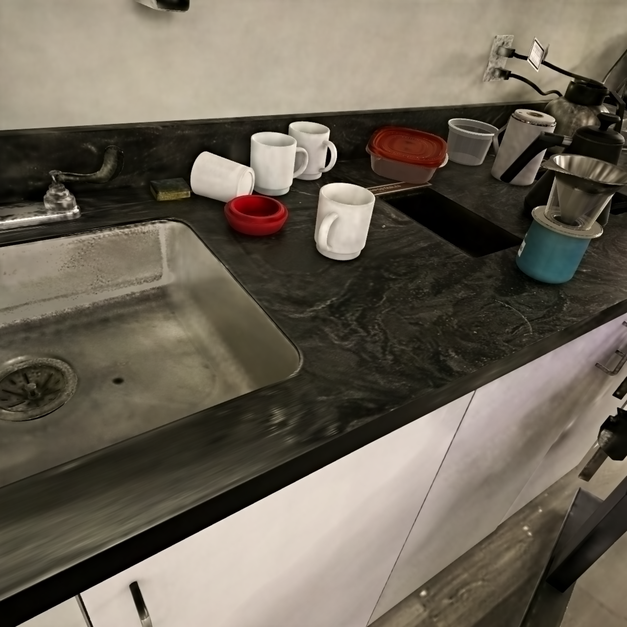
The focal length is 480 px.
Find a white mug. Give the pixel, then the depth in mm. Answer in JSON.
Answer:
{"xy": [280, 152], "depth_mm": 800}

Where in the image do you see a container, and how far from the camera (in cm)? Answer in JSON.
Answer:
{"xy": [425, 174], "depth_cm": 96.2}

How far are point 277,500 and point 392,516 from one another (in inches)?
12.26

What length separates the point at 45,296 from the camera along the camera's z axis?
70.0 centimetres

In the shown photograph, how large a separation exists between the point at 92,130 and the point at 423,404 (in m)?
0.63

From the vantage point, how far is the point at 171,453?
41.0cm

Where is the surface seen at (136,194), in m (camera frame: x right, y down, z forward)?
(-0.294, -0.199, 0.795)

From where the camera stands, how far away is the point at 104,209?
0.74m

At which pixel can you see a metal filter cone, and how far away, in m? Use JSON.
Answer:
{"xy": [567, 174], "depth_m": 0.627}

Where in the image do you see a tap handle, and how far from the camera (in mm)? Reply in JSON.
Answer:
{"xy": [114, 165], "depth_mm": 670}

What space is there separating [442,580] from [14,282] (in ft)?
3.81

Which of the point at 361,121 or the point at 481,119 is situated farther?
the point at 481,119

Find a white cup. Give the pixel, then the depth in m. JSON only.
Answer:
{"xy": [218, 172], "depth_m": 0.763}

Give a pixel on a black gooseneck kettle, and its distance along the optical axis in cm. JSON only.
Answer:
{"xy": [591, 147], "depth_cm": 81.2}

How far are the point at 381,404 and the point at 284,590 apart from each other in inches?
13.27

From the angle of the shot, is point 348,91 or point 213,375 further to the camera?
point 348,91

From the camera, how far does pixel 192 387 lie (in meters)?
0.67

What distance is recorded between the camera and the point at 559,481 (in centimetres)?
148.6

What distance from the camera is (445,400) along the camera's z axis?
543 millimetres

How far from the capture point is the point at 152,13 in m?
0.71

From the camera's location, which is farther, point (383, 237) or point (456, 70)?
point (456, 70)

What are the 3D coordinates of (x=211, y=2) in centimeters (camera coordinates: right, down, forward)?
(-15.9, -48.7, 74.8)

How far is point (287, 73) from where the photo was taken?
2.902 feet
